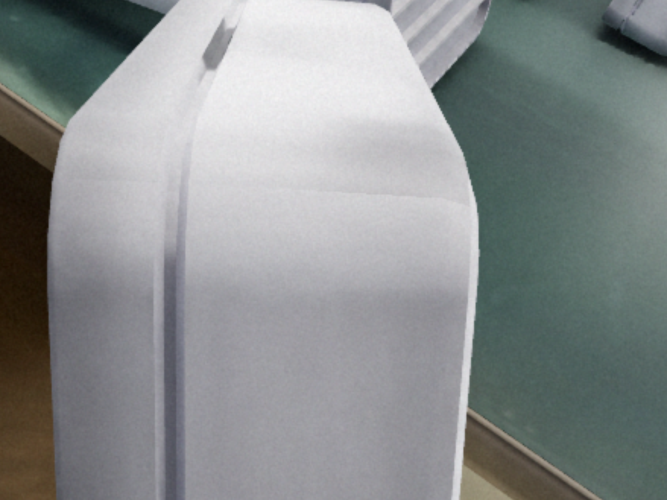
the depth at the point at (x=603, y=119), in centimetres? 40.6 cm
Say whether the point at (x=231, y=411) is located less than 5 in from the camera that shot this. Yes
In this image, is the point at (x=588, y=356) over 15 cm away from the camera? Yes
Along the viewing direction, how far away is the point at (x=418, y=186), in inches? 3.2 in
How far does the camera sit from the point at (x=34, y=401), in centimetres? 121.5 cm
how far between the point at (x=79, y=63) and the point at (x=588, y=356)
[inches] 6.6 in
